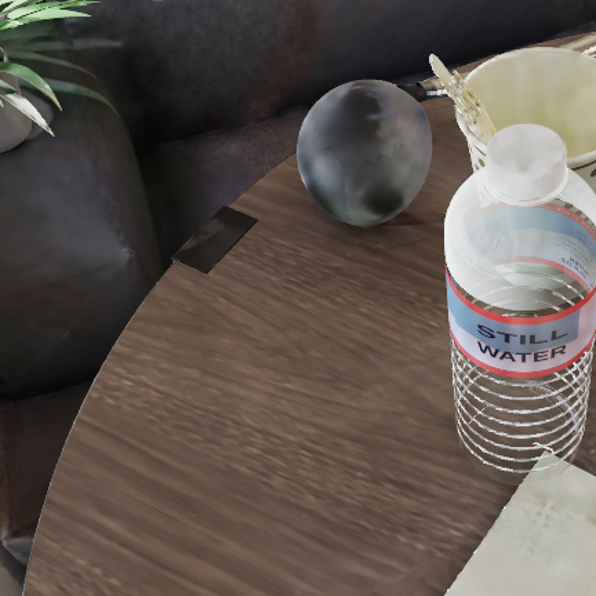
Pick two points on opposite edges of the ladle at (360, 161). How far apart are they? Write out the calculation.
Real size ≈ 8.4 cm
Edge pixels: (345, 222), (382, 81)
Size in pixels = sqrt((382 - 345)^2 + (222 - 81)^2) = 146 px
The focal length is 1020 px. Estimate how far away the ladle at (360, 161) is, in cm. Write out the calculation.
Distance from the camera = focal length * real size / size in pixels = 1020 * 8.4 / 146 = 58.7 cm
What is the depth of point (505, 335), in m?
0.401
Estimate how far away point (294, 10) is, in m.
1.581
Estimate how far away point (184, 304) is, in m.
0.590
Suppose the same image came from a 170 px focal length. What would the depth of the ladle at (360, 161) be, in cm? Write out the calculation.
Distance from the camera = focal length * real size / size in pixels = 170 * 8.4 / 146 = 9.8 cm
